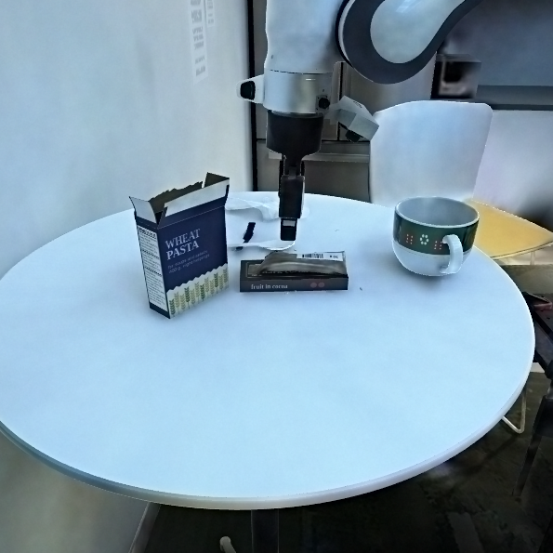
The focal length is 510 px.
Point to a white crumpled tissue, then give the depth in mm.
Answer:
[268,209], 945 mm

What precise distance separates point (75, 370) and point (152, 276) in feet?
0.485

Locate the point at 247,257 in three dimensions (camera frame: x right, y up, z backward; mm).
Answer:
(-46, 30, -820)

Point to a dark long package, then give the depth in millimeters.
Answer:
[259,282], 718 millimeters

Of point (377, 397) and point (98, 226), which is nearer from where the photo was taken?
point (377, 397)

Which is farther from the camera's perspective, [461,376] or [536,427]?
[536,427]

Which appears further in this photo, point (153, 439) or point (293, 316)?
point (293, 316)

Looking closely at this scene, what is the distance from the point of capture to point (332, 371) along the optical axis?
57.6cm

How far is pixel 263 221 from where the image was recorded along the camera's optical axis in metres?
0.948

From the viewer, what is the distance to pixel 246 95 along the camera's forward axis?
26.70 inches

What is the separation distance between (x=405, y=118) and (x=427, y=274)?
1077mm

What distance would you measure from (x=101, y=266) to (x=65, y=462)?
38.8 centimetres

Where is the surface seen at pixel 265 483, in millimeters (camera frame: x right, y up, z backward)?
(-10, -180, -445)

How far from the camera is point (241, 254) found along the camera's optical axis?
831 millimetres

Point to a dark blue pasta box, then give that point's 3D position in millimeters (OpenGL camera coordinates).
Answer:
(164, 240), at (-136, 44, -621)

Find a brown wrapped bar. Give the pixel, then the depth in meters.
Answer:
(283,264), 0.722 meters

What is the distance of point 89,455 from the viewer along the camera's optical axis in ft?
1.545

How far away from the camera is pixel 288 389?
549 mm

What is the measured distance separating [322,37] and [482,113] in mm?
1319

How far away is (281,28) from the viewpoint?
1.935ft

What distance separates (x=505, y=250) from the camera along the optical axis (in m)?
1.478
